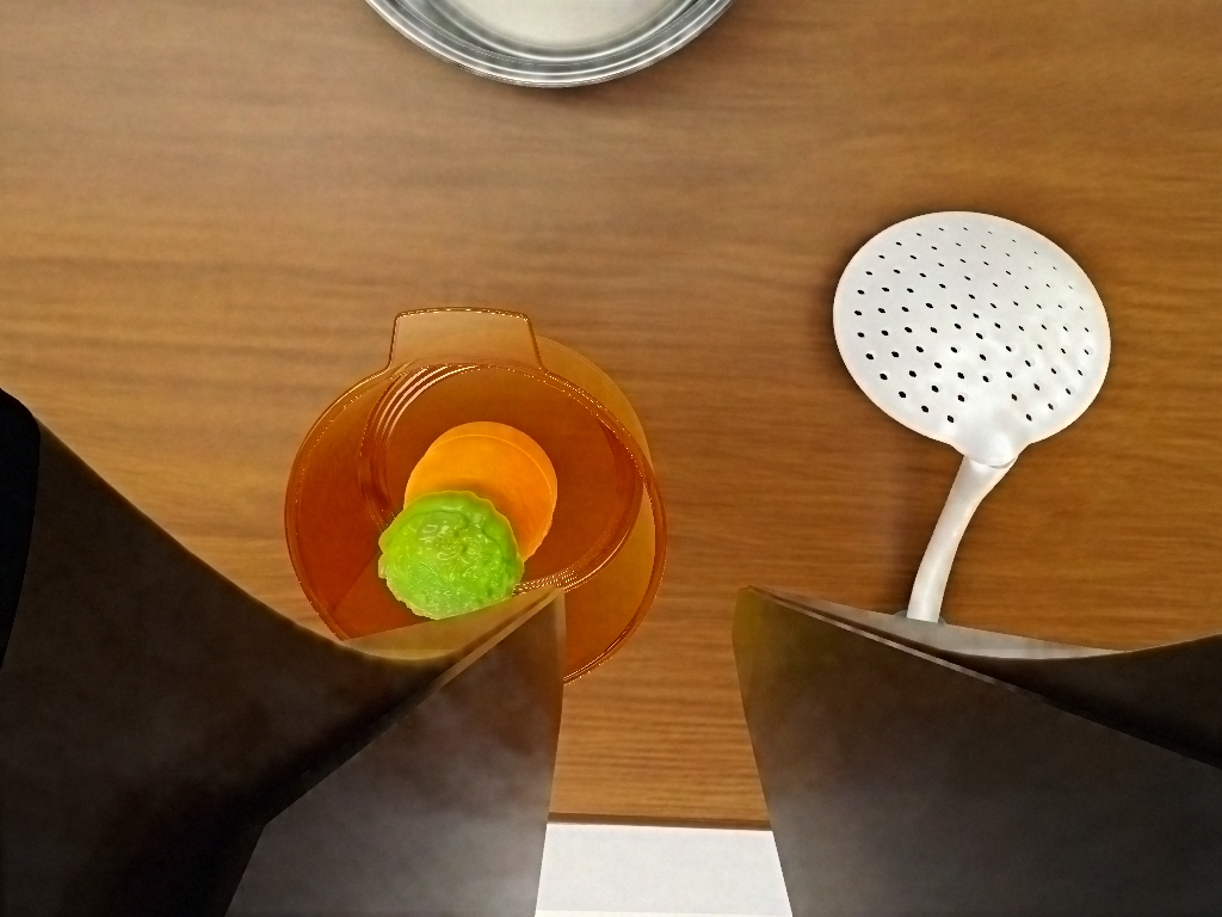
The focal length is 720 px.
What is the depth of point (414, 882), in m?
0.036
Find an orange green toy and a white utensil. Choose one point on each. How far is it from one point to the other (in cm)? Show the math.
Orange green toy: pixel (493, 516), depth ≈ 15.4 cm
White utensil: pixel (988, 426), depth ≈ 15.0 cm
Offset across the image ≈ 10.5 cm
Depth offset = 15.4 - 15.0 = 0.4 cm
Straight-line distance = √(offset across the image² + depth offset²) = √(10.5² + 0.4²) = 10.5 cm
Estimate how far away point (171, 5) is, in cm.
16.0
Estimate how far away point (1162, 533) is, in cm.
19.9
